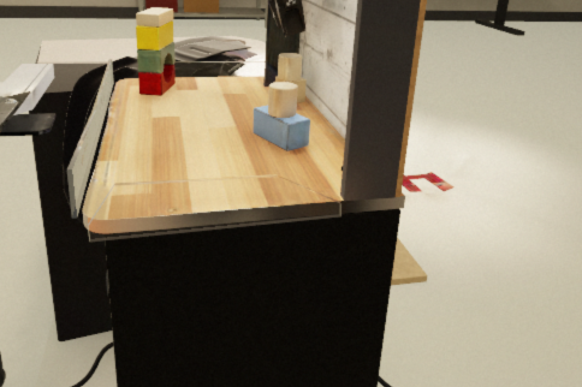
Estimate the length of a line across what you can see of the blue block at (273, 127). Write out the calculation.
Real size: about 6.2 cm
Edge pixels: (253, 122), (309, 136)
Size in pixels = sqrt((309 - 253)^2 + (136 - 122)^2) = 58 px
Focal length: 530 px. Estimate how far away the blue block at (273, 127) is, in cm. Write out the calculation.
Depth = focal length * real size / size in pixels = 530 * 6.2 / 58 = 56.7 cm
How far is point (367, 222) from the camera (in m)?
0.44
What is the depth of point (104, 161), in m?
0.48
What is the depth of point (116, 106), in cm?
62.9
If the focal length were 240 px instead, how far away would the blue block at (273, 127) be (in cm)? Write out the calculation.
Depth = focal length * real size / size in pixels = 240 * 6.2 / 58 = 25.7 cm
